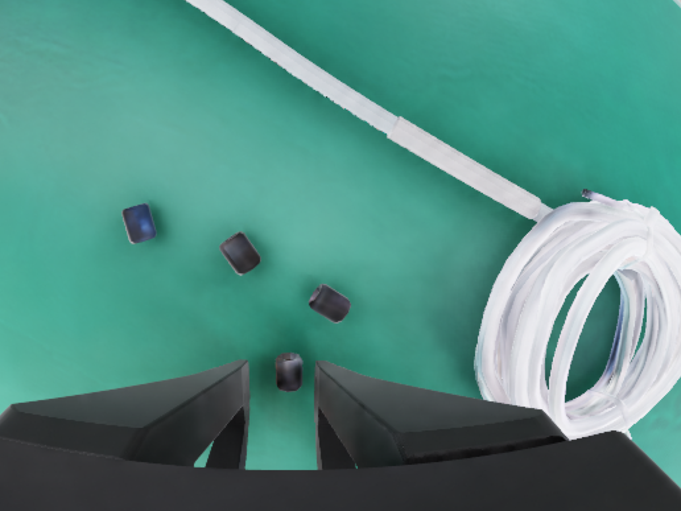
| the white coiled cable at (669, 280) to the surface at (561, 234) dist | 37 millimetres |
| the surface at (147, 413) to the loose black sleeve at (289, 379) dist | 70 millimetres |
| the surface at (448, 165) to the surface at (660, 291) dist | 74 millimetres |
| the surface at (536, 250) to the surface at (364, 416) dist | 72 millimetres |
| depth to the white coiled cable at (669, 280) | 97 millimetres |
| camera depth of the surface at (448, 165) | 102 millimetres |
| sensor-to-surface at (147, 413) distance | 42 millimetres |
